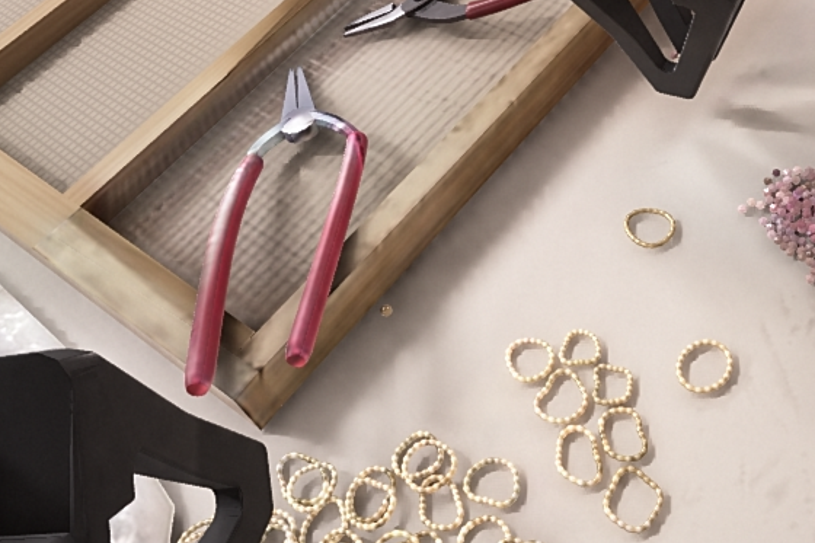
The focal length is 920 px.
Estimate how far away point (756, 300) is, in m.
0.28
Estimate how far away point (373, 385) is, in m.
0.30
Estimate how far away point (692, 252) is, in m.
0.30
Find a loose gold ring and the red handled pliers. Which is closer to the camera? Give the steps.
Loose gold ring: pixel (607, 497), depth ≈ 25.2 cm
Red handled pliers: pixel (476, 9), depth ≈ 37.9 cm
Comparison: 25.2 < 37.9
Closer to the camera: loose gold ring
